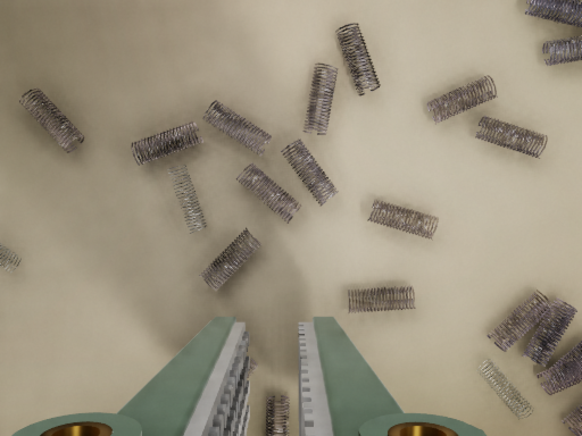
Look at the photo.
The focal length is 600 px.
The surface at (138, 181) and the dark spring located at (397, 301) sit about 0.07 meters from each other.
The estimated distance from the surface at (515, 53) to the surface at (439, 167) is 0.03 meters.
The picture puts the dark spring located at (397, 301) at a depth of 0.14 meters.
The surface at (535, 139) sits 0.14 meters from the camera.
